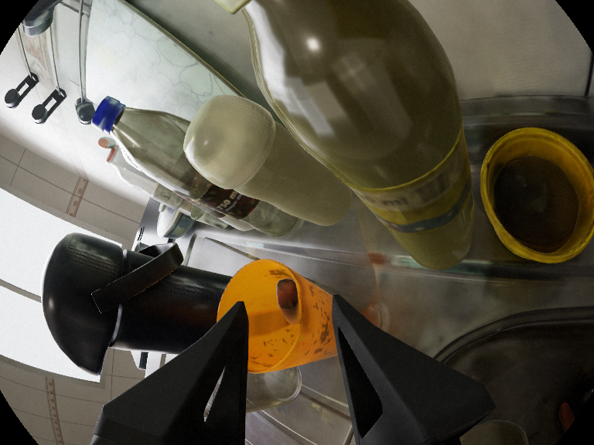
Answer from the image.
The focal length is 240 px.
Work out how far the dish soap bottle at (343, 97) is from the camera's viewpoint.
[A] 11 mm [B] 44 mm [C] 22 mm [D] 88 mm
[B]

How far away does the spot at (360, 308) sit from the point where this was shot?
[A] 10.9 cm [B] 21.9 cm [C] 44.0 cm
[B]

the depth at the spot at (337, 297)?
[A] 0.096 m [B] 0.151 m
[A]

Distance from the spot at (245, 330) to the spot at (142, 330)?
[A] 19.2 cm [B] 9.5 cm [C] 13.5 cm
[C]

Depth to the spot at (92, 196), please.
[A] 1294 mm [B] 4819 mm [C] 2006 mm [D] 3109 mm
[A]

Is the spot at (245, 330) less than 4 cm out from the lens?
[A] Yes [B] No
[B]

